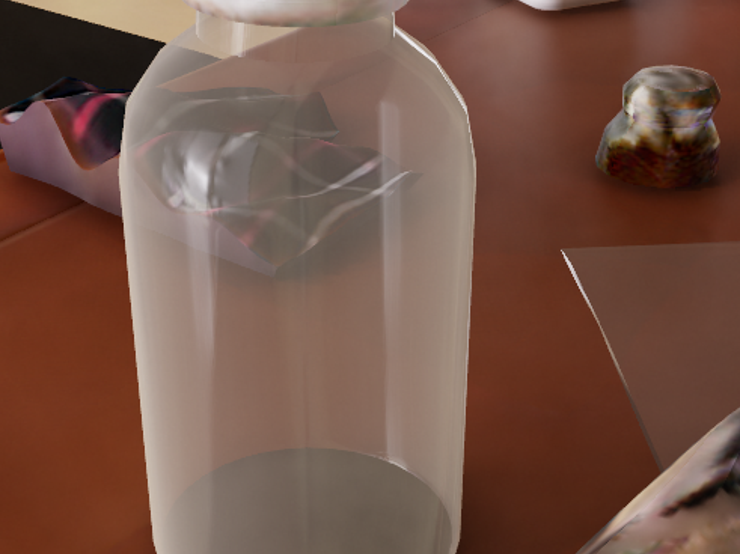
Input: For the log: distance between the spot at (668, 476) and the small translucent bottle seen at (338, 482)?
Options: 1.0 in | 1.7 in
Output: 1.7 in
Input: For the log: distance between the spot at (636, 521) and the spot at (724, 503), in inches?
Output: 0.4 in
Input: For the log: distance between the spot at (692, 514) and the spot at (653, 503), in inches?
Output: 0.2 in
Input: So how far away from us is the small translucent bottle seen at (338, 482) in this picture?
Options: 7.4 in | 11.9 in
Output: 7.4 in
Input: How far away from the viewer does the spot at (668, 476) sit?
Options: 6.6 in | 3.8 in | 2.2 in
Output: 6.6 in
